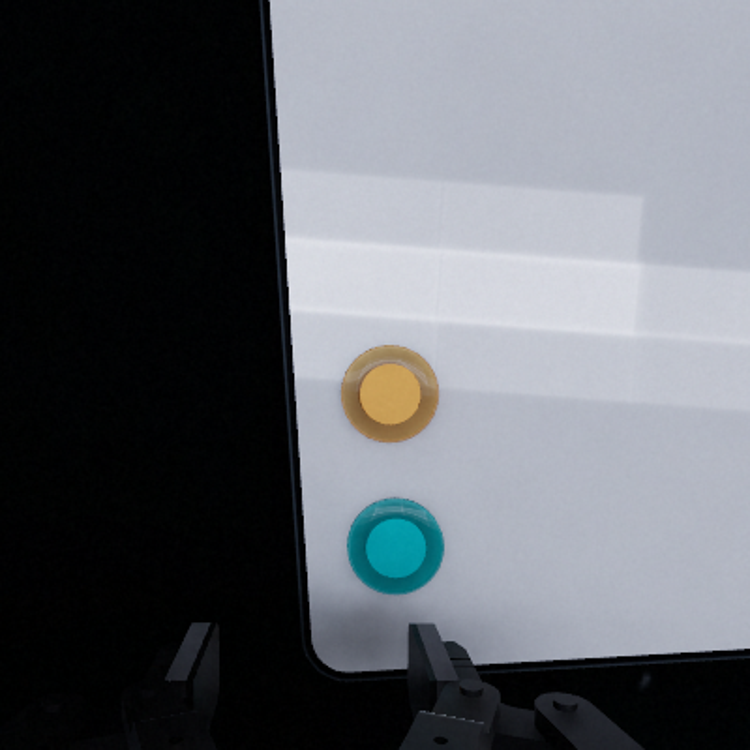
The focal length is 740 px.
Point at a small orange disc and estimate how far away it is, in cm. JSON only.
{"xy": [374, 404], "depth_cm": 22.1}
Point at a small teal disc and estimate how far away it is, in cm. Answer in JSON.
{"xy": [383, 540], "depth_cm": 22.3}
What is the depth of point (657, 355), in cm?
22.7
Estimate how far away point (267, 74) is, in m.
0.22
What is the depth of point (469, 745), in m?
0.13
